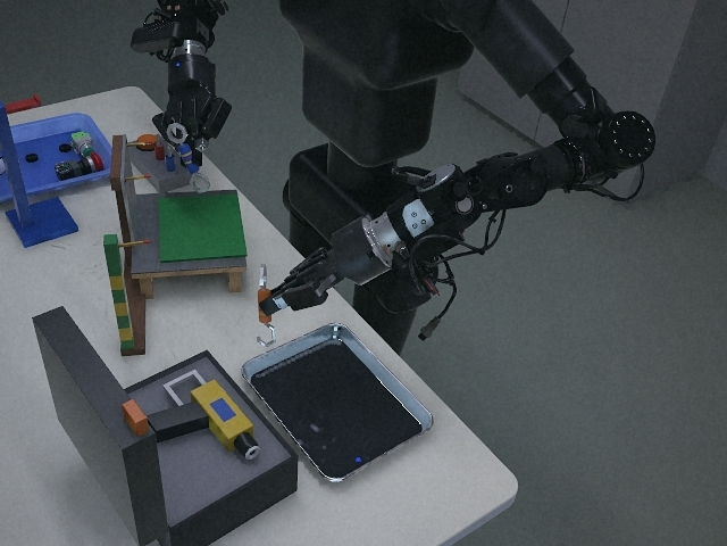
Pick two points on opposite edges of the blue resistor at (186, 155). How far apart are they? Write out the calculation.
True size ≈ 11.4 cm
Edges: (172, 124), (204, 192)
Size in pixels = √((204 - 172)² + (192 - 124)²) = 75 px
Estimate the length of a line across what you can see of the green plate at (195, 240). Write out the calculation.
True size ≈ 13.0 cm
Edges: (159, 230), (242, 225)
Size in pixels = √((242 - 159)² + (230 - 225)²) = 83 px
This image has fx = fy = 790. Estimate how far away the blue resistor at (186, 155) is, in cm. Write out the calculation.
Depth = focal length × true size / size in pixels = 790 × 11.4 / 75 = 120.1 cm
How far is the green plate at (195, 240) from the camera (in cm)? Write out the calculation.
Depth = focal length × true size / size in pixels = 790 × 13.0 / 83 = 123.7 cm
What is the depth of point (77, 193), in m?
1.42
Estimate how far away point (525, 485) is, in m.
1.88
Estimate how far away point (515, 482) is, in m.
1.02
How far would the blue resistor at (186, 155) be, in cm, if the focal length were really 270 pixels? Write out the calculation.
Depth = focal length × true size / size in pixels = 270 × 11.4 / 75 = 41.0 cm
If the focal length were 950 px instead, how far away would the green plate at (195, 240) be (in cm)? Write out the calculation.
Depth = focal length × true size / size in pixels = 950 × 13.0 / 83 = 148.8 cm
